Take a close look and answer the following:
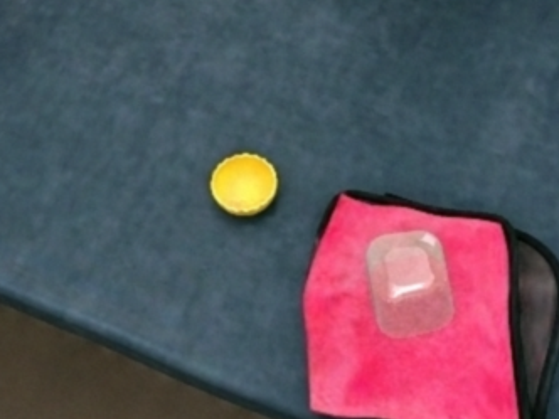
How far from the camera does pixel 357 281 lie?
1095 millimetres

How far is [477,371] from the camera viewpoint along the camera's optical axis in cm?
105.9

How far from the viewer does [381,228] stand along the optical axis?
3.653 feet

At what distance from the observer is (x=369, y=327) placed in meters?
1.078

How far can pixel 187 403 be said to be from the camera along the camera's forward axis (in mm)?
1891

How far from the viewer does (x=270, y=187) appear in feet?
3.794

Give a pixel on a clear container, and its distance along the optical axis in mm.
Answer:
(415,259), 1065 mm

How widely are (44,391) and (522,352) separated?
0.958 m

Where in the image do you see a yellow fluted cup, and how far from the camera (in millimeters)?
(248,196), 1161 millimeters

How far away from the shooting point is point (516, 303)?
1083mm

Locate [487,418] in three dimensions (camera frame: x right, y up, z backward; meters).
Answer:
(0.132, -0.133, -1.042)

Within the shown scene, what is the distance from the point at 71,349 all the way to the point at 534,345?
0.951 metres

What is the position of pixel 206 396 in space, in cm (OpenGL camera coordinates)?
(-8.6, -21.8, -189.3)

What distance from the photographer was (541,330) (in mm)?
1089
